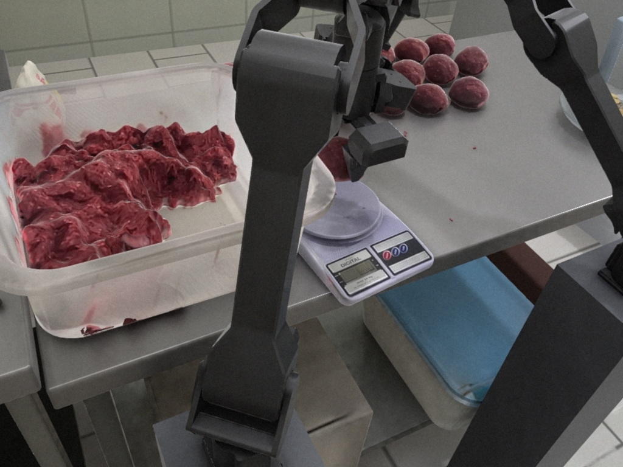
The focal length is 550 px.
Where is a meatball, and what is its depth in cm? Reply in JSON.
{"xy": [437, 66], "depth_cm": 113.4}
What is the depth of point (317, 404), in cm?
99.2
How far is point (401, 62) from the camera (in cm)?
111.2
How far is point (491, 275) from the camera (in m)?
1.360
